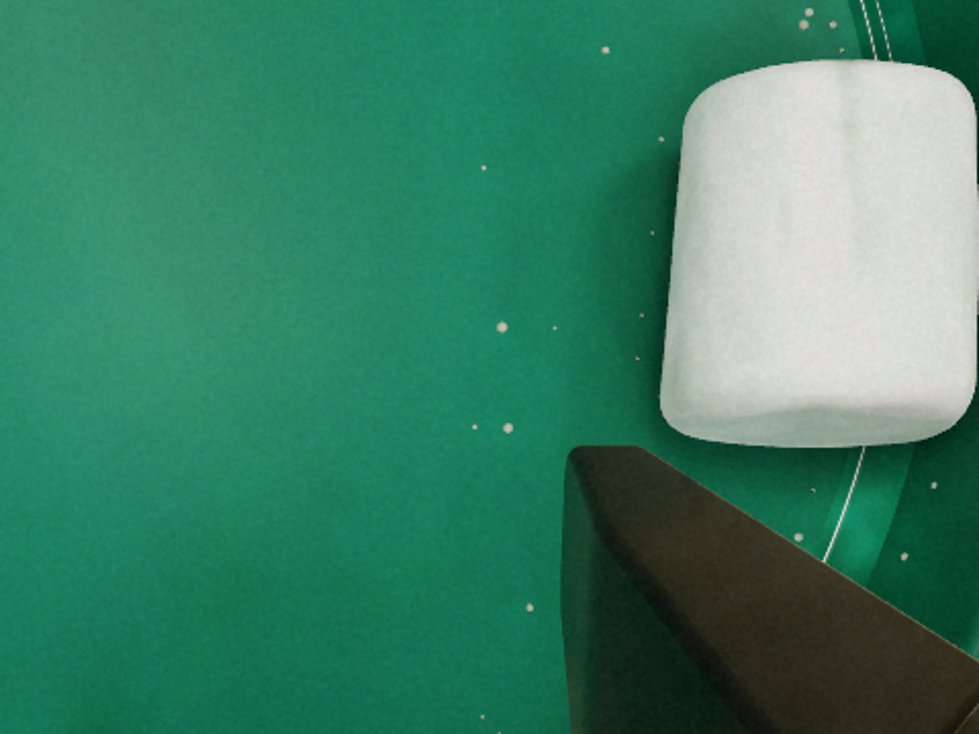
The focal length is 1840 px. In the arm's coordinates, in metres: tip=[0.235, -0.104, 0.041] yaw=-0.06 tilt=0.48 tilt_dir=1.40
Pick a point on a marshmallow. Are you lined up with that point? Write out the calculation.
Marshmallow: at (826, 156)
Where the gripper would land: (255, 513)
Error right in the picture ≈ 0.047 m
Error up in the picture ≈ 0.030 m
Picture right, in the arm's axes = (cos(yaw), sin(yaw)) = (cos(-0.06), sin(-0.06)) = (0.998, -0.060)
Picture up, in the arm's axes = (-sin(yaw), cos(yaw)) = (0.060, 0.998)
Move = error right * picture right + error up * picture up = 0.047 * (0.998, -0.060) + 0.030 * (0.060, 0.998) = (0.049, 0.027) m
Goal = tip + move = (0.235, -0.104) + (0.049, 0.027) = (0.284, -0.077) m
Distance to move = sqrt(0.049^2 + 0.027^2) = 0.056 m
Lined up (within 0.02 m)? 0.056 >= 0.02, so no
